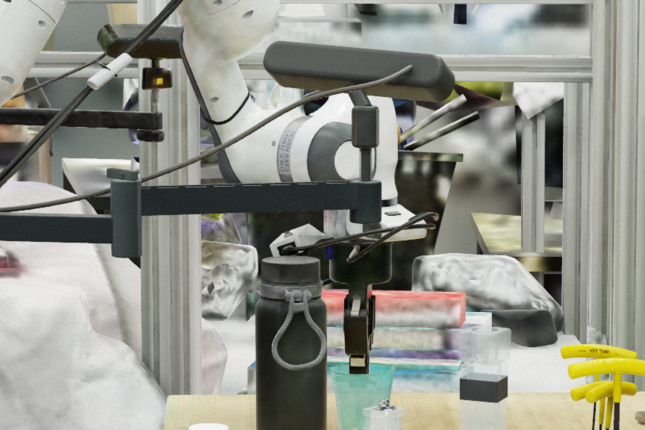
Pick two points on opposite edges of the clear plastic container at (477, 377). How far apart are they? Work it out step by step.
True size ≈ 5.9 cm
Opposite edges: (459, 377), (507, 377)
Size in pixels = 507 - 459 = 48 px
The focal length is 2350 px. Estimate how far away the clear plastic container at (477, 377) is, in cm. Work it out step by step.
Distance from the camera = focal length × true size / size in pixels = 2350 × 5.9 / 48 = 288.9 cm
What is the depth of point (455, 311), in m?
3.288
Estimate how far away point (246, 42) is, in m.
2.578
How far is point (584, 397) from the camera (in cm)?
249.8
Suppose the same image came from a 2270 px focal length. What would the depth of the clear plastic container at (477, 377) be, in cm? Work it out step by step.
Distance from the camera = focal length × true size / size in pixels = 2270 × 5.9 / 48 = 279.0 cm
